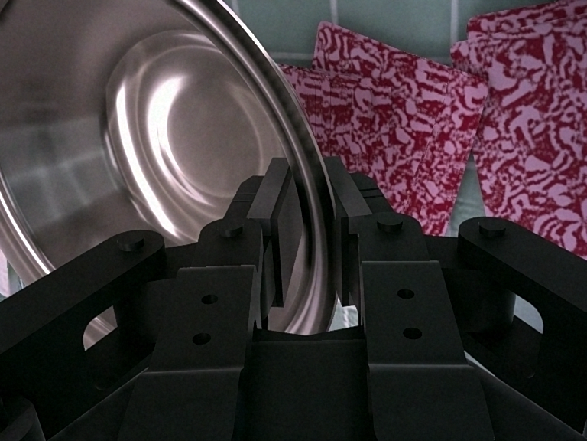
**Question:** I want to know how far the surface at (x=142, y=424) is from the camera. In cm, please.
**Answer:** Estimated at 6.3 cm.

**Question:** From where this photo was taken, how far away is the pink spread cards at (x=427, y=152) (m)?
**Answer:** 0.229 m from the camera.

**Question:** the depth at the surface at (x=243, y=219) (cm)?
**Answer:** Around 12.1 cm.

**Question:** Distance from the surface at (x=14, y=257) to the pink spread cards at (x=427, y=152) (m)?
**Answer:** Looks like 0.153 m.

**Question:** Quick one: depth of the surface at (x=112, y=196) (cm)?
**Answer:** I'd say 21.5 cm.

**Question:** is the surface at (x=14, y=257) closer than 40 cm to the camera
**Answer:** yes

